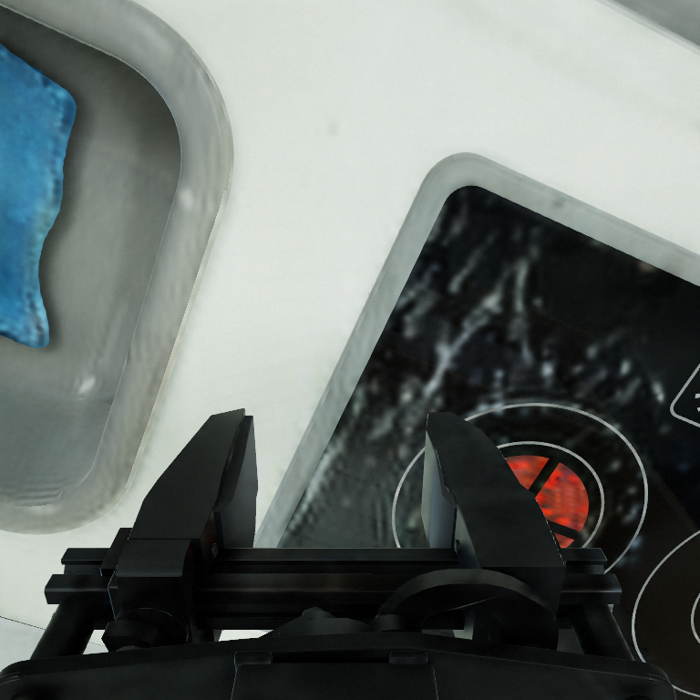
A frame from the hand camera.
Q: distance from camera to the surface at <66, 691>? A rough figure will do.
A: 9cm
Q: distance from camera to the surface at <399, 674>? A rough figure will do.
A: 8cm
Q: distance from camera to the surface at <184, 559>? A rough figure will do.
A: 10cm
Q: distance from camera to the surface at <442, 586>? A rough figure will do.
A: 9cm
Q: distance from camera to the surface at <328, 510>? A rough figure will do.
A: 22cm
